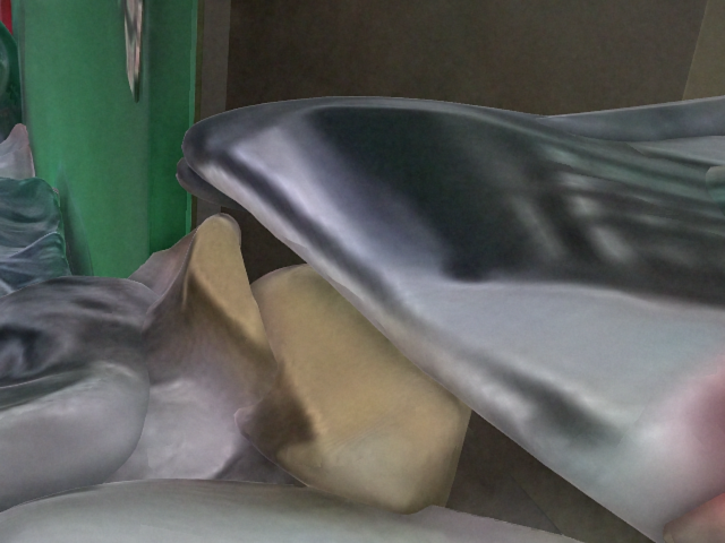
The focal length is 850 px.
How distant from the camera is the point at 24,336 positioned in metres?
0.309

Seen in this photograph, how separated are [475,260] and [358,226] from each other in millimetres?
42

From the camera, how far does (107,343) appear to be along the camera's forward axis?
0.296 m

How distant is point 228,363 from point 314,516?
76 millimetres

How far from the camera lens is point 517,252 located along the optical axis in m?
0.246

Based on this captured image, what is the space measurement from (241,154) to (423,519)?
0.152 metres

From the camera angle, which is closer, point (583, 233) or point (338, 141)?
point (583, 233)

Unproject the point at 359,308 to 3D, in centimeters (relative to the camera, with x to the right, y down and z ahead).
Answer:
(-0.1, 1.1, 24.9)

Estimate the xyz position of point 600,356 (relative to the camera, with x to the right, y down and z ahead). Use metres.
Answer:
(0.057, 0.020, 0.203)

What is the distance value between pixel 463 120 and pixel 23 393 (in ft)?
0.567

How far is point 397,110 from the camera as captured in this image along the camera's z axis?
1.017 feet

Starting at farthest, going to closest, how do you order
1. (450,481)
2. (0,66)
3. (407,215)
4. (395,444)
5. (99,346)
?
1. (0,66)
2. (99,346)
3. (407,215)
4. (450,481)
5. (395,444)

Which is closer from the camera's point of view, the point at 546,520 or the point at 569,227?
the point at 569,227

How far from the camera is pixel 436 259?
25.8 cm

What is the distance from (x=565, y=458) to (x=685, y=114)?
201 millimetres

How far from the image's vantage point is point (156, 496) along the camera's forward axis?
220mm

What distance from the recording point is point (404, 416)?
0.212 meters

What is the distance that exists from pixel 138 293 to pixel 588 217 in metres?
0.175

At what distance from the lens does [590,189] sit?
0.268m

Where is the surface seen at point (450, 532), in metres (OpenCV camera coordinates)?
(0.021, 0.063, 0.206)

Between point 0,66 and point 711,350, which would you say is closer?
point 711,350

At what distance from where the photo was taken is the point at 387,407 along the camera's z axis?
0.726 ft

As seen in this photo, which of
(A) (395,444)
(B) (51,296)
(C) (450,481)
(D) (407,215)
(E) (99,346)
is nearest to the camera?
(A) (395,444)
